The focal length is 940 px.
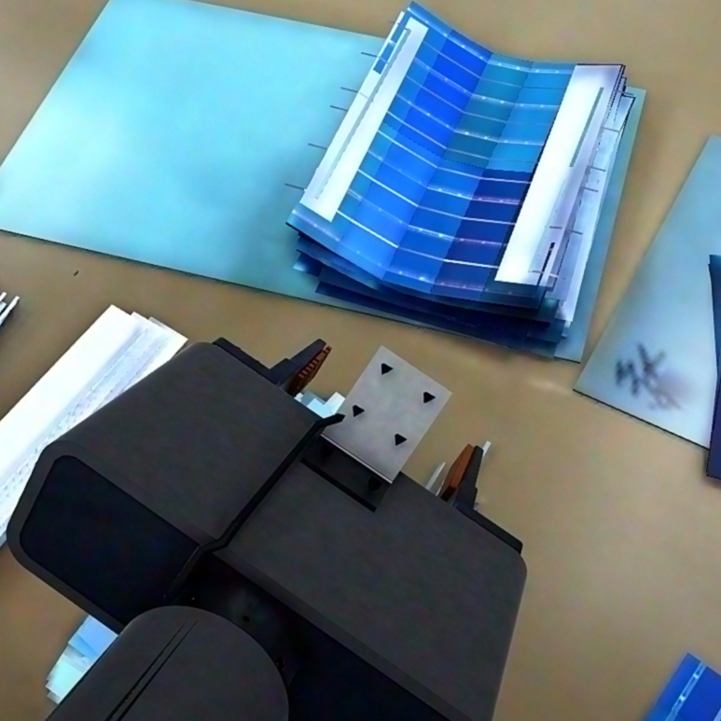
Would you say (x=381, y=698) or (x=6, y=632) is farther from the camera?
(x=6, y=632)

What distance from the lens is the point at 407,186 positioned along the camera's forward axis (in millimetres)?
623

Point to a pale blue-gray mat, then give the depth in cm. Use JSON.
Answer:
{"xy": [665, 319], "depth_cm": 58.8}

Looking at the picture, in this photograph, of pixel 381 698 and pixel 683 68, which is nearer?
pixel 381 698

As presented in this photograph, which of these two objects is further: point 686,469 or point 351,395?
point 686,469

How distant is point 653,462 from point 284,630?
0.358 m

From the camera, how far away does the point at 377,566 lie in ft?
0.863

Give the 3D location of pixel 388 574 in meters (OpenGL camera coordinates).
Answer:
(0.008, -0.060, -0.263)

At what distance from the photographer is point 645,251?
61.9 cm

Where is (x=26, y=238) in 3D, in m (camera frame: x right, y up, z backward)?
(-0.231, 0.084, -0.647)

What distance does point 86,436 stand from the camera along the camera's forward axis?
245 millimetres

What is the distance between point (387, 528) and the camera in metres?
0.280

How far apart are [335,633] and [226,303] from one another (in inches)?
15.65

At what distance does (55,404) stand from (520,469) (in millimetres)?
280

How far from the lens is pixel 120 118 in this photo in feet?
2.295

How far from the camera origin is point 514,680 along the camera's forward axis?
0.482 m

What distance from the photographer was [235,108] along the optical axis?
70.0 cm

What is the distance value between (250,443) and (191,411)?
20mm
